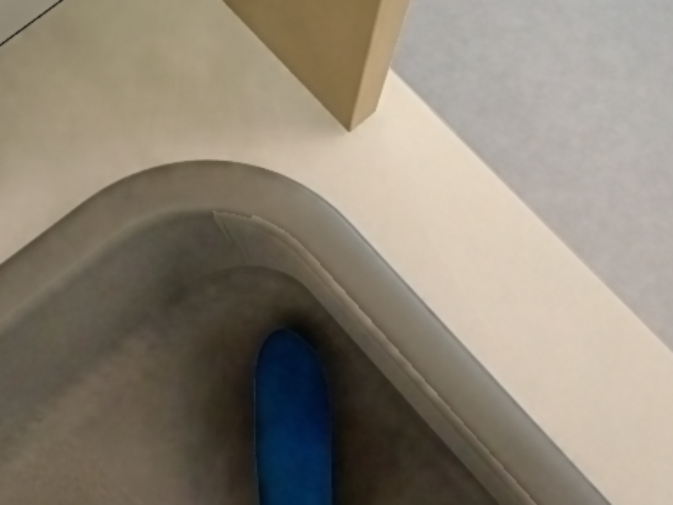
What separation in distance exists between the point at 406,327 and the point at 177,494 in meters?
0.104

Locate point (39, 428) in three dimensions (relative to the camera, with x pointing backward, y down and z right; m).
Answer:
(-0.195, 0.056, -0.094)

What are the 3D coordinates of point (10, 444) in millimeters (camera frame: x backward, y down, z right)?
(-192, 60, -102)

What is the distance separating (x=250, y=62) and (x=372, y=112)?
0.033 m

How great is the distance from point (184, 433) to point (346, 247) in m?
0.096

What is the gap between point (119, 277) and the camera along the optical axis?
0.160 m

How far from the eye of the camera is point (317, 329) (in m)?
0.210

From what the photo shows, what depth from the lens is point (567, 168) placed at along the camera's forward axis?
0.905 meters

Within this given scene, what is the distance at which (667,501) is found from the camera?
14.4cm

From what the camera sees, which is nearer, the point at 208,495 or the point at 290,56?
the point at 290,56

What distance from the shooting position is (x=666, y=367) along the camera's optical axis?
15.1 cm

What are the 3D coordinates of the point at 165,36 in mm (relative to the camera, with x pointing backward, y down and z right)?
(-160, -55, -43)

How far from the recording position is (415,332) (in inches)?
5.63

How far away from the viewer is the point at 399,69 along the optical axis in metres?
0.921

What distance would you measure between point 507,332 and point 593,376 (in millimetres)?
21

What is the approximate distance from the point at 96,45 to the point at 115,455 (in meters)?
0.124

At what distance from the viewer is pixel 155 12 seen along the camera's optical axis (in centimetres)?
16.1

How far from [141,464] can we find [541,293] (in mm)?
131

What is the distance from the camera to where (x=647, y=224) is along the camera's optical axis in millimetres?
896
